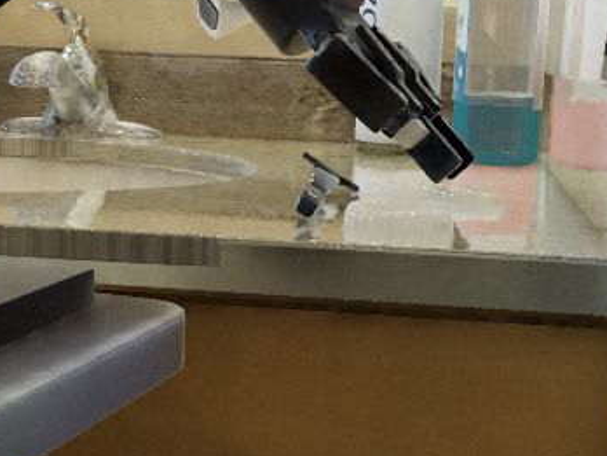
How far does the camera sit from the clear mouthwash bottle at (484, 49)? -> roughly 917 mm
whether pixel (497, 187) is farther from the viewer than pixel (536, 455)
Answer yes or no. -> yes
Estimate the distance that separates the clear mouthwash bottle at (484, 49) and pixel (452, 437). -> roughly 430 mm
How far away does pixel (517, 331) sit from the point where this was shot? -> roughly 566 mm
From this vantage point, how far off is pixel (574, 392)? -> roughly 567 mm
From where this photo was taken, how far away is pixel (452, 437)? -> roughly 579 mm
